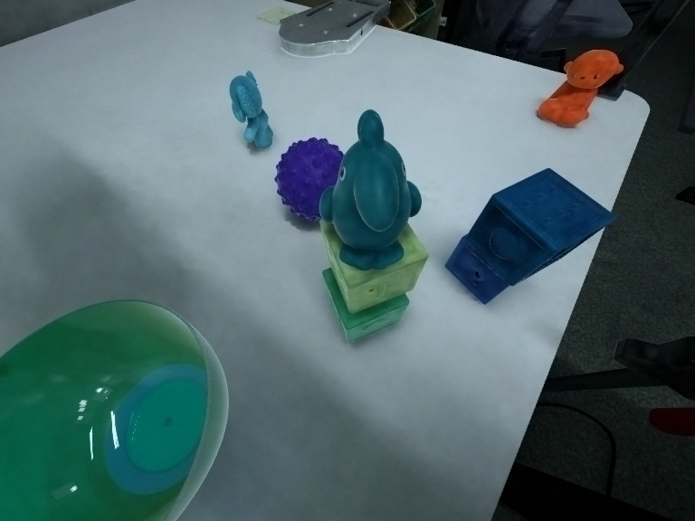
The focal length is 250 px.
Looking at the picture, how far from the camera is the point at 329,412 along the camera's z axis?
0.684 feet

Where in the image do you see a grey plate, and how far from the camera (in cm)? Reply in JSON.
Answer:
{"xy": [318, 34], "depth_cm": 51.6}

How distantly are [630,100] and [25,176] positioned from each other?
0.921 meters

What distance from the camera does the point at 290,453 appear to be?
196mm

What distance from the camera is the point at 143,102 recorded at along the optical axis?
17.91 inches

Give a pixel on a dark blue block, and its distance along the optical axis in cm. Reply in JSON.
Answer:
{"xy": [511, 244], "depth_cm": 18.0}

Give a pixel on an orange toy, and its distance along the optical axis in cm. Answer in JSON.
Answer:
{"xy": [554, 110], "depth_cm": 36.9}

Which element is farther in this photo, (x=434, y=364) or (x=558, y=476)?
(x=558, y=476)

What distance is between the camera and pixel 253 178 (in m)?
0.348

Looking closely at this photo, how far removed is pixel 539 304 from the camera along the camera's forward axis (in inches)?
9.69

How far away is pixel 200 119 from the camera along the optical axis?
1.383 ft

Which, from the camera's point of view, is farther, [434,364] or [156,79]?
[156,79]

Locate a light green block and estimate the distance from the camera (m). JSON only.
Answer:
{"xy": [385, 288], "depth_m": 0.173}

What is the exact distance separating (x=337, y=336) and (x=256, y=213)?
184 mm

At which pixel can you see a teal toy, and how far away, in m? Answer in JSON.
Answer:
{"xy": [376, 176], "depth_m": 0.098}

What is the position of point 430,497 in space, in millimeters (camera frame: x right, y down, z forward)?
(59, 169, 181)

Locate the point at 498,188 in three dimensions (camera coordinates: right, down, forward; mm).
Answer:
(190, -91, 321)

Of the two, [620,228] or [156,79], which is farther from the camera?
[620,228]

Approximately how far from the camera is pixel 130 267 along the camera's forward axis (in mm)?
285

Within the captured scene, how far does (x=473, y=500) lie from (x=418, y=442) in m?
0.047

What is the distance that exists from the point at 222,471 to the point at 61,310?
239 millimetres

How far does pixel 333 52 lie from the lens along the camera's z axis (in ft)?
1.693
